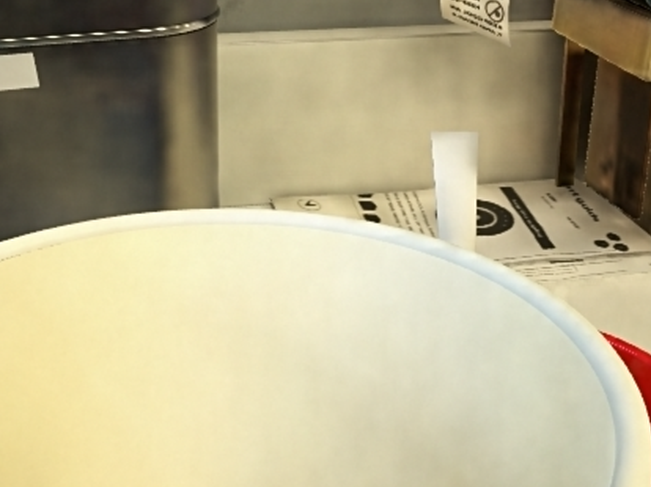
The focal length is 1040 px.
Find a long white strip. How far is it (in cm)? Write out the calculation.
Location: (458, 206)
Endpoints: (435, 191), (476, 191)
Size in pixels = 476 − 435 = 41 px
Real size ≈ 1.1 cm
Distance = focal length × real size ÷ size in pixels = 1040 × 1.1 ÷ 41 = 27.9 cm
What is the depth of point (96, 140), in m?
0.38
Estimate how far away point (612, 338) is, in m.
0.28
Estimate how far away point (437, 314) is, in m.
0.14
